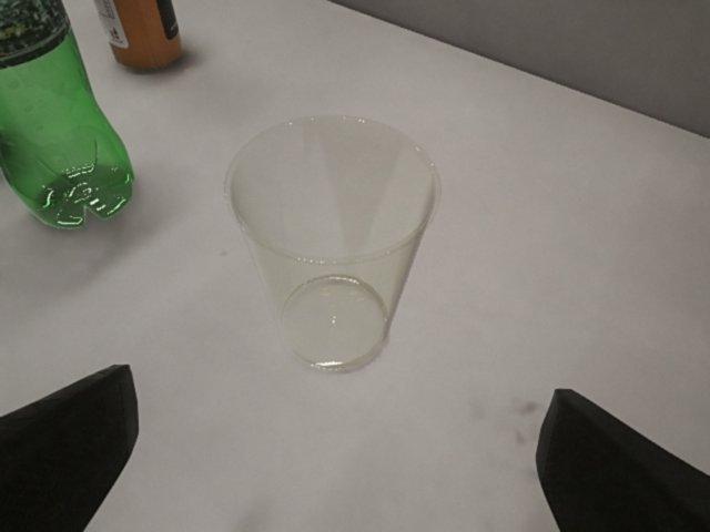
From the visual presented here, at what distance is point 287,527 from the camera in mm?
186

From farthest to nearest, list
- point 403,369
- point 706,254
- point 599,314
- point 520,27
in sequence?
point 520,27, point 706,254, point 599,314, point 403,369

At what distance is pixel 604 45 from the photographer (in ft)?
1.146

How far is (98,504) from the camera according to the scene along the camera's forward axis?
0.339 ft

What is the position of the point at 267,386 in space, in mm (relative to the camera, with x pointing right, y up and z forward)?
(-40, -55, 221)

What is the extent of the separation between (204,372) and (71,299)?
84 millimetres

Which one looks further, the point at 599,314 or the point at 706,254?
the point at 706,254

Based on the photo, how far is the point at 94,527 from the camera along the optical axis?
0.184 m

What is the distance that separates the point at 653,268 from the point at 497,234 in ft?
0.288

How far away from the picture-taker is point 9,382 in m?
0.218

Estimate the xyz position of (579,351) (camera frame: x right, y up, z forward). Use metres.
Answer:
(0.111, -0.042, 0.237)

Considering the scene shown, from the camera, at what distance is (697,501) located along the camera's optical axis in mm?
71

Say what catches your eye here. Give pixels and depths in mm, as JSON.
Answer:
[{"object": "transparent cup", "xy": [307, 234], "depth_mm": 230}]

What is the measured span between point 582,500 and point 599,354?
16.0cm

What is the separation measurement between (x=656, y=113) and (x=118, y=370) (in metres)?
0.396

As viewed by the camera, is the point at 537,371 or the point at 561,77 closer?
the point at 537,371

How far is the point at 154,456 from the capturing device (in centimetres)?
20.1

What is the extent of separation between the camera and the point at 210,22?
0.426 metres
